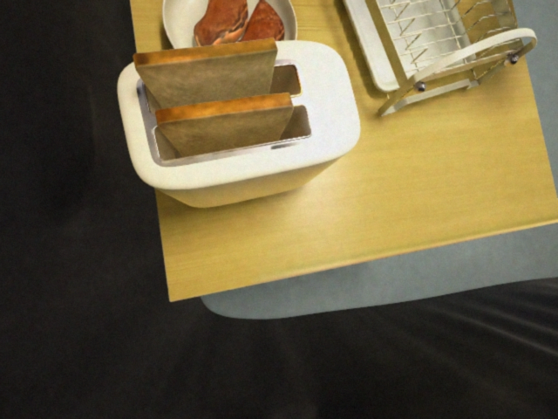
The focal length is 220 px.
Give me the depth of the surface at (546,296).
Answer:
Close to 109.3 cm.
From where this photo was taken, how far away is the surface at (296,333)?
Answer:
Approximately 93.7 cm.
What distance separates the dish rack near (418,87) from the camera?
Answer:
Somewhere near 35.4 cm.
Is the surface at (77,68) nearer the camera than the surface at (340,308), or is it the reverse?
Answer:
It looks like the surface at (77,68) is nearer.
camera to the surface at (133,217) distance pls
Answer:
I'd say 51.2 cm.
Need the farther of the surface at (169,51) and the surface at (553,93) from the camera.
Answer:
Probably the surface at (553,93).
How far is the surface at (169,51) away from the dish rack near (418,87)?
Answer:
Somewhere around 36.0 cm.
